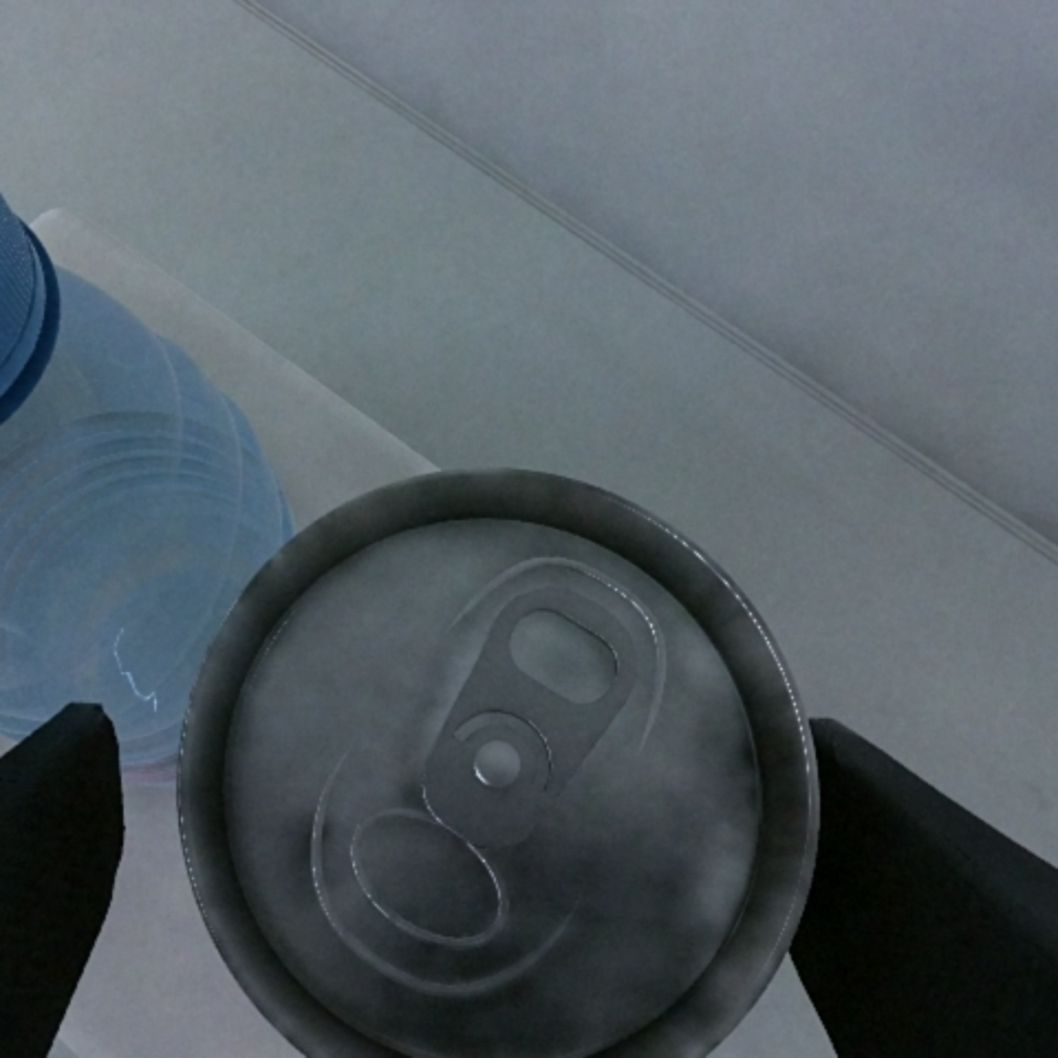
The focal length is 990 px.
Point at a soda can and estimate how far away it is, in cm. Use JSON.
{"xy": [468, 757], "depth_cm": 8.6}
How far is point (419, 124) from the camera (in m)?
0.471
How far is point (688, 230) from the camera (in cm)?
40.7
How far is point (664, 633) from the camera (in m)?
0.092
